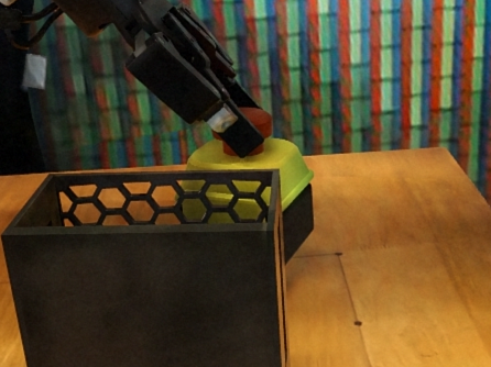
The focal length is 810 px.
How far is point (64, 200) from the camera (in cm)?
76.8
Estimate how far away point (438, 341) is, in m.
0.533
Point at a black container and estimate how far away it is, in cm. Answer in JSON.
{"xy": [206, 355], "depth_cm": 41.8}
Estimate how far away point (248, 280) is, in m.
0.399
